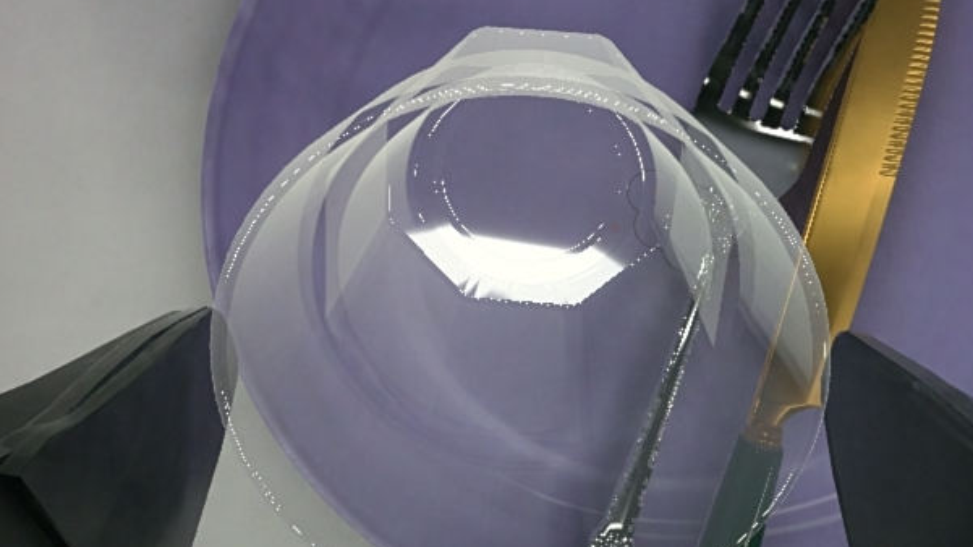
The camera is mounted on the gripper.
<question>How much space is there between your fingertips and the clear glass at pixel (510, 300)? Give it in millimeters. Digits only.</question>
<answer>74</answer>
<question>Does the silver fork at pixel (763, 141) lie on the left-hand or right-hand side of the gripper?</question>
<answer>right</answer>
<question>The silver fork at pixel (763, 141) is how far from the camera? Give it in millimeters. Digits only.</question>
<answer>210</answer>
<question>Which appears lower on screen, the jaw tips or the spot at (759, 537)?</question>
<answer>the spot at (759, 537)</answer>
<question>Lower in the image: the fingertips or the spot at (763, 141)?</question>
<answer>the fingertips</answer>
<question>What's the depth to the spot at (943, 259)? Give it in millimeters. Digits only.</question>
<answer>221</answer>
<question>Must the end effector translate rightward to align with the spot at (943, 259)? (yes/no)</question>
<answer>yes</answer>
